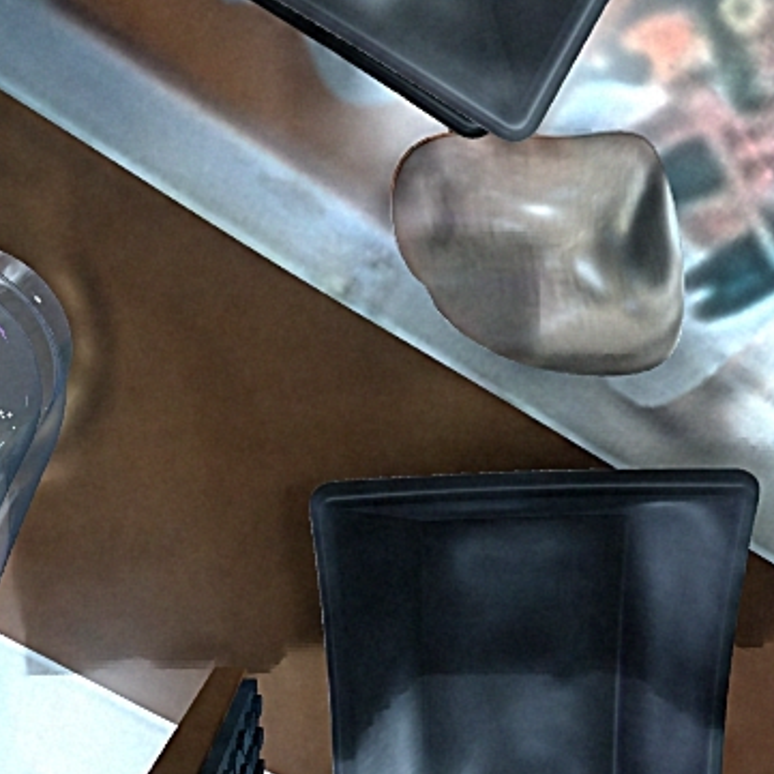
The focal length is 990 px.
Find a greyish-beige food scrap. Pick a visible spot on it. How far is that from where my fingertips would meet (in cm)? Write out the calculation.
Where the fingertips would meet: at (528, 698), depth ~ 16.0 cm
Greyish-beige food scrap: at (571, 296), depth ~ 15.6 cm
Forward = object depth - fingertip depth = 15.6 - 16.0 = -0.4 cm
Right of the fingertips ~ 0.7 cm
Down from the fingertips ~ -6.6 cm
Total distance = sqrt(forward**2 + right**2 + down**2) = sqrt((-0.4)**2 + 0.7**2 + (-6.6)**2) = 6.6 cm
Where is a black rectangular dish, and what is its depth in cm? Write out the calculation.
Pixel: (472, 631)
Edges: (330, 733), (726, 713)
Apparent size = sqrt((726 - 330)**2 + (733 - 713)**2) = 397 px
Real size ~ 6.5 cm
Depth = focal length * real size / apparent size = 990 * 6.5 / 397 = 16.2 cm
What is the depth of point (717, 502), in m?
0.152
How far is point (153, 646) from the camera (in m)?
0.179
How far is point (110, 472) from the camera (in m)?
0.169
